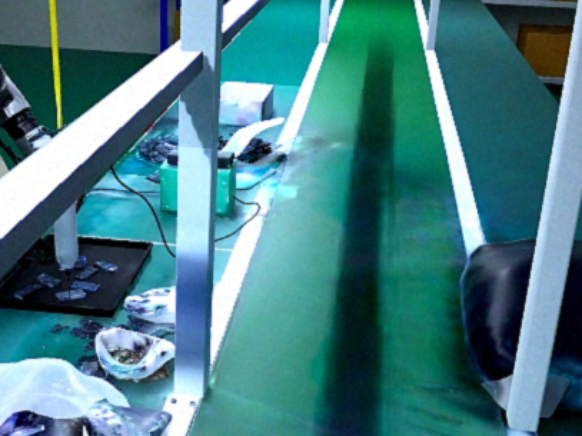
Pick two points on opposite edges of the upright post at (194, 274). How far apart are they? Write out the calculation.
Physical span ≈ 4.4 cm
Edge pixels: (176, 274), (212, 275)
Span in pixels = √((212 - 176)² + (275 - 274)²) = 36 px
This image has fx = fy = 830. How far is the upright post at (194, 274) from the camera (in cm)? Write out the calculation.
Depth = focal length · physical span / span in pixels = 830 · 4.4 / 36 = 101.4 cm
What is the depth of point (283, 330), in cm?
122.0
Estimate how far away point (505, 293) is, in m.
1.186
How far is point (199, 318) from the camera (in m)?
1.005
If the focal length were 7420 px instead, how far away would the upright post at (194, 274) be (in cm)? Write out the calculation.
Depth = focal length · physical span / span in pixels = 7420 · 4.4 / 36 = 906.9 cm
